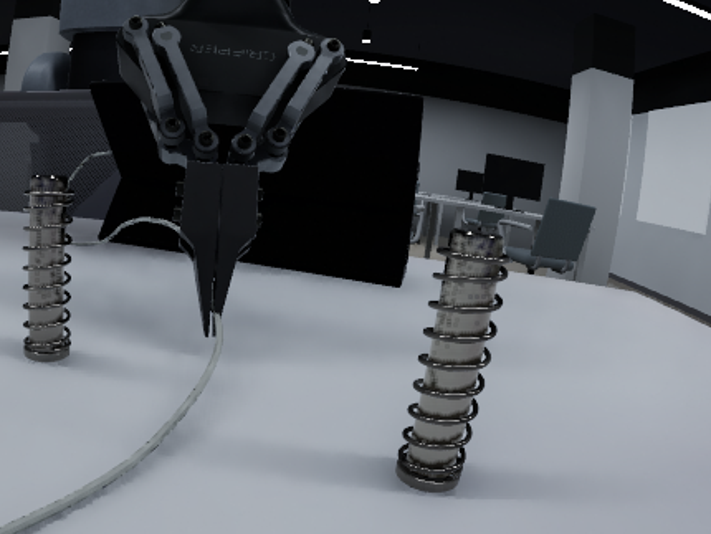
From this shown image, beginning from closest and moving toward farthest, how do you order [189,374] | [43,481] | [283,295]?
[43,481], [189,374], [283,295]

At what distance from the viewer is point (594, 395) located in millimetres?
191

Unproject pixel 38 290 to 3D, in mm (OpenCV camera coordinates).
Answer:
(-94, 6, 139)

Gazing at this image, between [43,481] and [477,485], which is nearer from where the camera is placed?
[43,481]

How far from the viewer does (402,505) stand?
10.7cm

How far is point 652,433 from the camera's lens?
15.9cm

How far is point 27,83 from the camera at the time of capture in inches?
26.06

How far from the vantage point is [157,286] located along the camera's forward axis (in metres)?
0.26

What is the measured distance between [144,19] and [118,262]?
0.567 feet

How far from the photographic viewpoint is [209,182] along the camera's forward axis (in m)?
0.18

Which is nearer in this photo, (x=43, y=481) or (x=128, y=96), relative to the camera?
(x=43, y=481)

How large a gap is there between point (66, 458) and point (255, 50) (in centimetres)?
16.2

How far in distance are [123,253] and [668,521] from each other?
33.5 centimetres

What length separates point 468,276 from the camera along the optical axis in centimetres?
10.5

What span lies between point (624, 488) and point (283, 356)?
0.12 meters

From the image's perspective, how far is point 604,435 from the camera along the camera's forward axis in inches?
6.09

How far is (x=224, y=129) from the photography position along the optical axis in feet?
1.11

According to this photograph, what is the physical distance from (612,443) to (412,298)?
7.09 inches

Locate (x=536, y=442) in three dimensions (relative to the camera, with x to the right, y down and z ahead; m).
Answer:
(0.055, 0.050, 0.146)

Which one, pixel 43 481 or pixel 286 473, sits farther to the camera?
pixel 286 473

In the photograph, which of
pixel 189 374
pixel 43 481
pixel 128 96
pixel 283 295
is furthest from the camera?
pixel 128 96

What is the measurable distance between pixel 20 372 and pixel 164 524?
0.269 ft

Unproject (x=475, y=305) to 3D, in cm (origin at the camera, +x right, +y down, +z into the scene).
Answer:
(2.5, 0.8, 10.7)
